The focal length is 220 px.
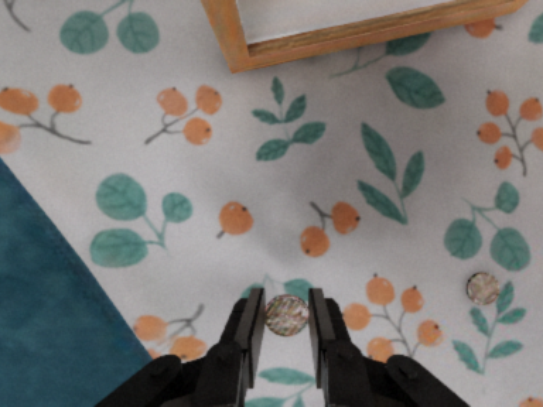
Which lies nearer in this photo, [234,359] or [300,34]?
[234,359]

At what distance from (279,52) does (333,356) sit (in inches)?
6.88

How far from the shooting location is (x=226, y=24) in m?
0.121

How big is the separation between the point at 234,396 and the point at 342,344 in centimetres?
3.8

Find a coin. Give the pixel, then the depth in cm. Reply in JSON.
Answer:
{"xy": [293, 322], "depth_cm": 11.8}

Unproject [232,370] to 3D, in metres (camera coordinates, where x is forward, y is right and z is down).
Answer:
(0.068, -0.011, 0.052)

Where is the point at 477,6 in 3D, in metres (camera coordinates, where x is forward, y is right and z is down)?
(0.136, 0.144, -0.138)

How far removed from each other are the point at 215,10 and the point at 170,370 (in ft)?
0.508

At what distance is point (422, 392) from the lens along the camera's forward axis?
56mm

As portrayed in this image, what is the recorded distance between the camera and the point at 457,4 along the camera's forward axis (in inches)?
5.41

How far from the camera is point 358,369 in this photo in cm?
6.4

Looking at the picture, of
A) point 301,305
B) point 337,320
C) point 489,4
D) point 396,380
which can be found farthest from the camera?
point 489,4

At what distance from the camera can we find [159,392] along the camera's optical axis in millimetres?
64

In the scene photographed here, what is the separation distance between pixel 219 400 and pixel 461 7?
0.827 feet

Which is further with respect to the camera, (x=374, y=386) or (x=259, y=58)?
(x=259, y=58)

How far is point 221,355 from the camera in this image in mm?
72

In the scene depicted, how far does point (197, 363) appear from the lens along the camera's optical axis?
0.253ft

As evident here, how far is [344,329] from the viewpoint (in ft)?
0.284
